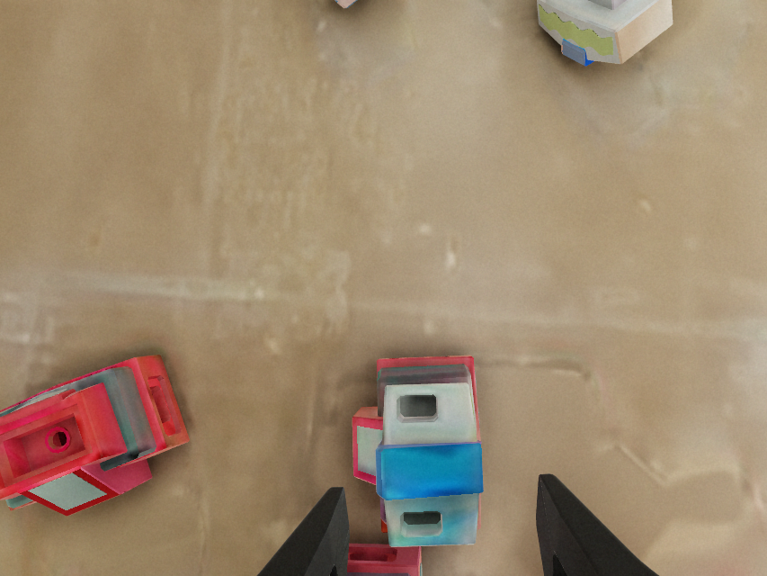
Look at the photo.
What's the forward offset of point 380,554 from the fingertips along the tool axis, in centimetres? 2.7 centimetres
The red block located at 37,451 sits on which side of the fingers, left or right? left
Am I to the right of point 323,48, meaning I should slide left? yep
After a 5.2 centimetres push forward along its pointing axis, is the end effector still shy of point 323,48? yep
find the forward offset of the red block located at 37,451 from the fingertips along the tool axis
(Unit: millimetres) 30 millimetres
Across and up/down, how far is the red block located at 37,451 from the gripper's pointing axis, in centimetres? left by 11.1 centimetres / down by 1.3 centimetres
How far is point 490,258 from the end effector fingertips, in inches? 3.2 inches
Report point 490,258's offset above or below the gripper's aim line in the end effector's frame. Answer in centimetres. up by 2.7 centimetres
